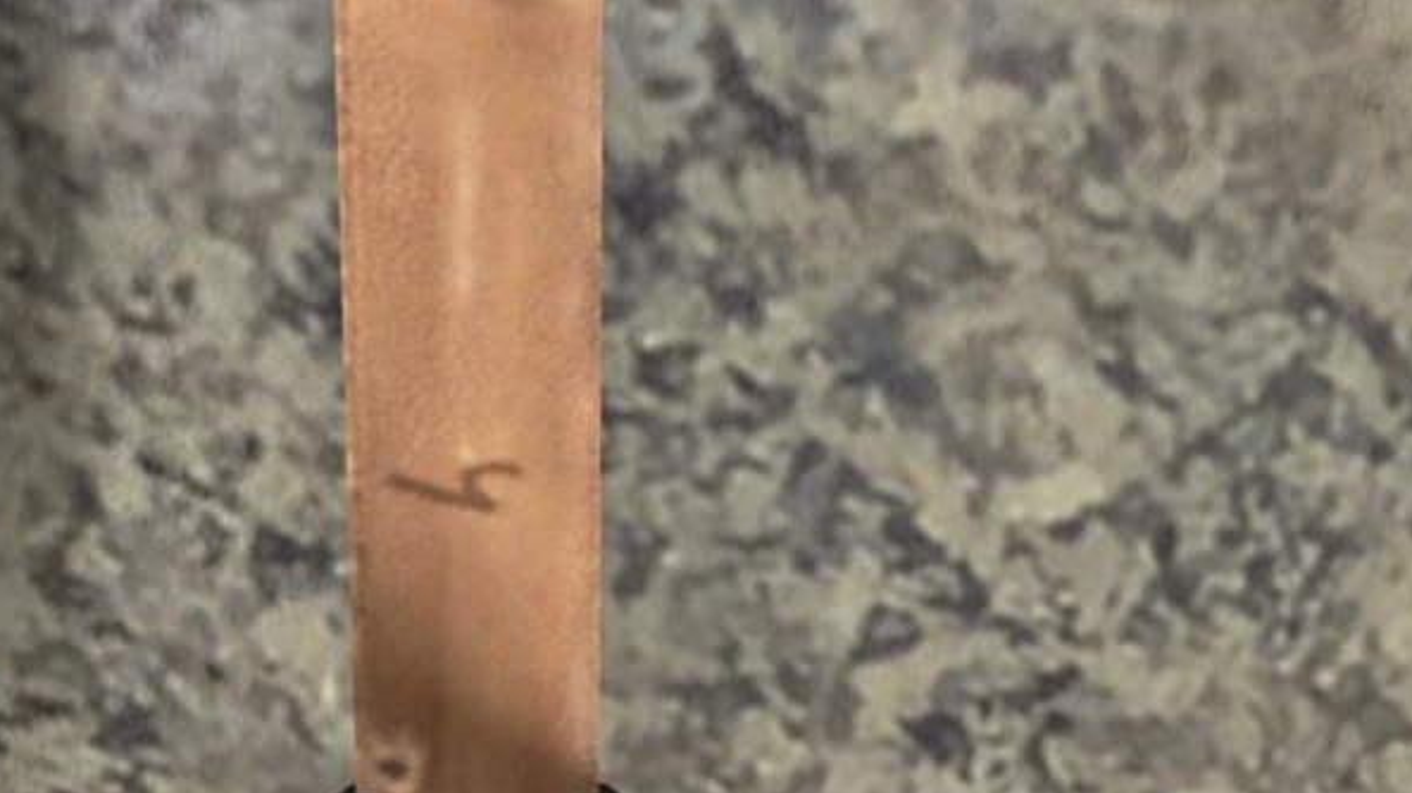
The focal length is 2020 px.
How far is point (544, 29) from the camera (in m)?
0.156
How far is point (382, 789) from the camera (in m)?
0.171
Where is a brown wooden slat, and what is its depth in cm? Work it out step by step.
Location: (434, 122)
Edge pixels: (345, 433), (600, 433)
Size in the image = 600 - 345 = 255 px
True size ≈ 2.1 cm
Distance from the camera = focal length * true size / size in the image = 2020 * 2.1 / 255 = 16.6 cm
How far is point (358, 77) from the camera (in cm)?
15.7
